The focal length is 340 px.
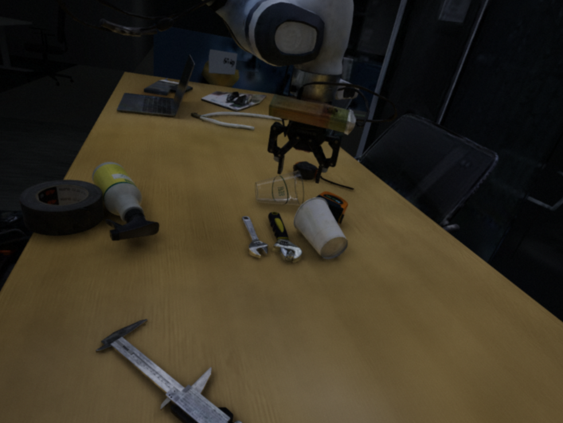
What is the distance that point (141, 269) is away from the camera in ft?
1.838

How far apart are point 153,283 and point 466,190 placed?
32.29 inches

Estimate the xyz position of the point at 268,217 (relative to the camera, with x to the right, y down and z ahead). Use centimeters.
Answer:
(-3.1, 1.3, 78.7)

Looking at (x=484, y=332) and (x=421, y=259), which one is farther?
(x=421, y=259)

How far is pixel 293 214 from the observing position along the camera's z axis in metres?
0.818

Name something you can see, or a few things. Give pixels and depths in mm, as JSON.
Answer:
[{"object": "laptop", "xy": [131, 100], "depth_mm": 1453}, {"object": "silver adjustable wrench", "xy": [255, 248], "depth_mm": 650}, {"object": "spray bottle", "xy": [120, 200], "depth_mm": 640}, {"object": "silver caliper", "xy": [217, 417], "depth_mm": 358}, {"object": "dark grey tape roll", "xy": [66, 199], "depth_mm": 671}, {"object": "white paper cup", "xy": [326, 233], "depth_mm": 652}]

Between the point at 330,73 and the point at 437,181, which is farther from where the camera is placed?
the point at 437,181

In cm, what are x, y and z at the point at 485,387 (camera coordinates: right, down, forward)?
(28.2, 24.3, 47.0)

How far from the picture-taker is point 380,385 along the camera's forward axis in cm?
44.3

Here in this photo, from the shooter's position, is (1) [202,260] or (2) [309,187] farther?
(2) [309,187]

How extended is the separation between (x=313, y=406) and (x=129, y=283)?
1.056 ft

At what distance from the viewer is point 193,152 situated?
1066 mm

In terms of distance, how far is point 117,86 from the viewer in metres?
1.673

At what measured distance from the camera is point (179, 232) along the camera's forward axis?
2.207ft

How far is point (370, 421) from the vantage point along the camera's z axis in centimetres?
39.9

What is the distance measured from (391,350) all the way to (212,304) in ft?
0.901

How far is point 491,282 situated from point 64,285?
783 mm

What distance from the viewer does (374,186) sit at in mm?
1084
